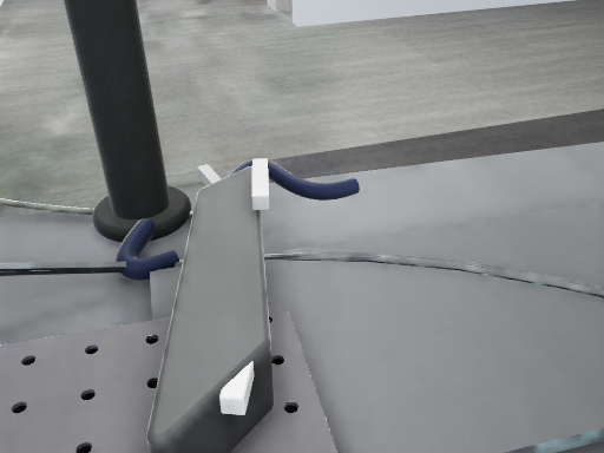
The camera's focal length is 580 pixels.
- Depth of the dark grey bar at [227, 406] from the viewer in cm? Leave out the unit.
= 18.7
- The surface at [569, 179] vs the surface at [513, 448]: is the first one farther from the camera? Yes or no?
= yes
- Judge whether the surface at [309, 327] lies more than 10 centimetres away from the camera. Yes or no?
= yes
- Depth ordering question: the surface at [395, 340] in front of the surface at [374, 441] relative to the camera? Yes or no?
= no
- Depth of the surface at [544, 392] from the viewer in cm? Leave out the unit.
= 23.5
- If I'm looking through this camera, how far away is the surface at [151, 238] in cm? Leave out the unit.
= 33.9
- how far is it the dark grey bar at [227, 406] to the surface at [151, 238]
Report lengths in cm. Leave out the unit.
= 17.3
